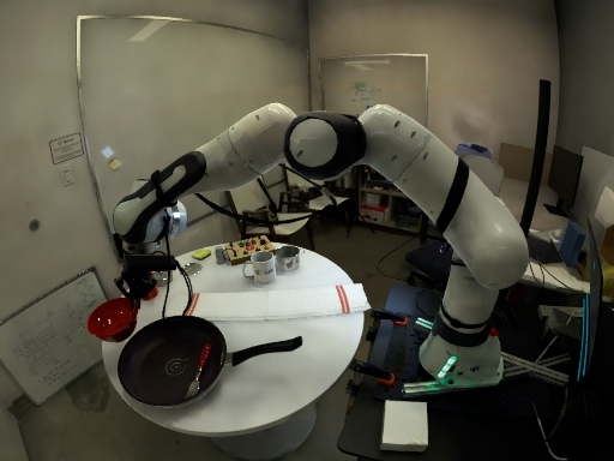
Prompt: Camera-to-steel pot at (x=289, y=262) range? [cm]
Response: About 101.4 centimetres.

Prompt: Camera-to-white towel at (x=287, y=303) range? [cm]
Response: About 86.9 centimetres.

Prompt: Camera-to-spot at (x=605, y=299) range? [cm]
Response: About 64.4 centimetres.

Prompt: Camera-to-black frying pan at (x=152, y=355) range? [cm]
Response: About 64.5 centimetres.

